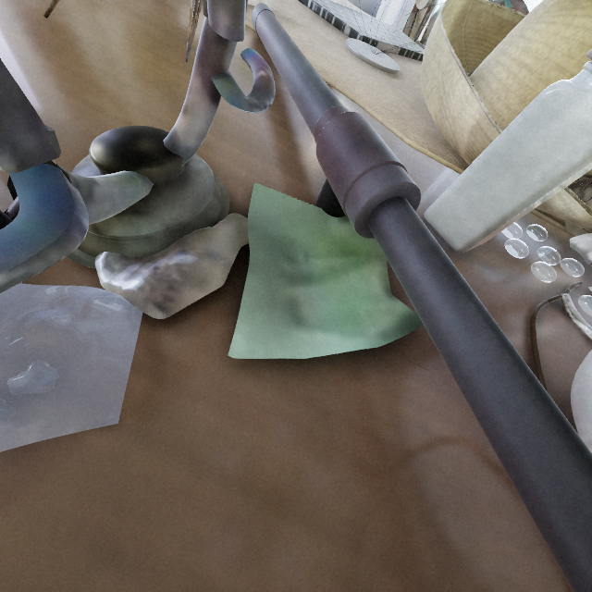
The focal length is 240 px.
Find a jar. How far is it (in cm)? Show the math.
Position in the image: (507, 180)
Edge pixels: (500, 133), (558, 191)
Size in pixels = √((558 - 500)² + (191 - 133)²) = 82 px
Physical size ≈ 4.8 cm
Depth = focal length × physical size / size in pixels = 240 × 4.8 / 82 = 14.0 cm
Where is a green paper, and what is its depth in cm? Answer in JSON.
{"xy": [286, 299], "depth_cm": 10.2}
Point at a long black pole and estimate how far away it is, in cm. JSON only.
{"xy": [369, 203], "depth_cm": 9.7}
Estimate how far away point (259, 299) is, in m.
0.096
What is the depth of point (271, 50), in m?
0.210
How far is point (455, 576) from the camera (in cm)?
7.6
